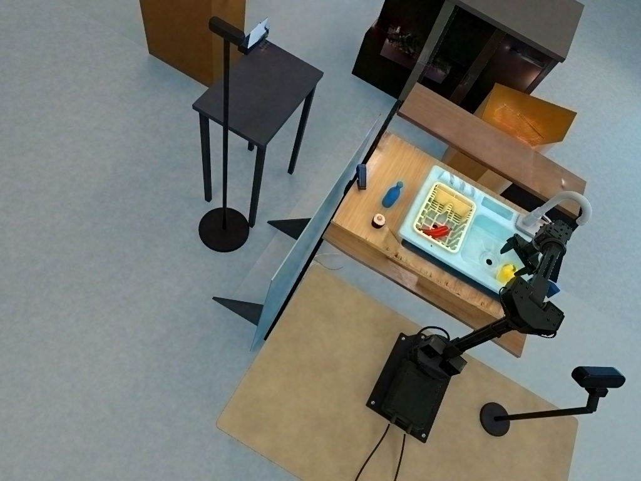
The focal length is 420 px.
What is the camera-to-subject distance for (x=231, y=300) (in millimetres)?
1647

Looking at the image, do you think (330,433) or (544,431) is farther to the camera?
(544,431)

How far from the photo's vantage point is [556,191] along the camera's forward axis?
4.104ft

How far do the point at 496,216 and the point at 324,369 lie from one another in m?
0.622

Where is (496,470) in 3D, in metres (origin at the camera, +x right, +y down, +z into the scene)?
(0.405, 0.529, 0.974)

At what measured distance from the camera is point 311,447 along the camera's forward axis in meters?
0.915

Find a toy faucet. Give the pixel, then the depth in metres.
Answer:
[528,227], 1.153 metres

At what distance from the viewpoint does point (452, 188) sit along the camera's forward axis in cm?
116.9

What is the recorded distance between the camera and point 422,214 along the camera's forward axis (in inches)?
46.28

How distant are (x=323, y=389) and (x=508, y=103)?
1.554 meters

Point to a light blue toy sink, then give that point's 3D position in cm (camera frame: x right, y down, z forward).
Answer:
(492, 217), at (46.8, -6.4, 115.5)

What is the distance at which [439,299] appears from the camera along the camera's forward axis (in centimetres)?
112.0

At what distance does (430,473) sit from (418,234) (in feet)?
1.808

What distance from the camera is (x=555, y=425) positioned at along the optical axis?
1049 mm

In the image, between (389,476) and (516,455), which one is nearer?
(389,476)

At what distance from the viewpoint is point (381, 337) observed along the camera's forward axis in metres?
1.054

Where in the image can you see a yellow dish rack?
(462,208)

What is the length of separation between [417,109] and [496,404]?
84.1 centimetres

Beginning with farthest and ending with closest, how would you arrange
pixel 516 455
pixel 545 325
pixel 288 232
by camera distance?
pixel 288 232, pixel 516 455, pixel 545 325

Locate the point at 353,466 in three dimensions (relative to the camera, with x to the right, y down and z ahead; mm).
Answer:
(72, 489, 915)
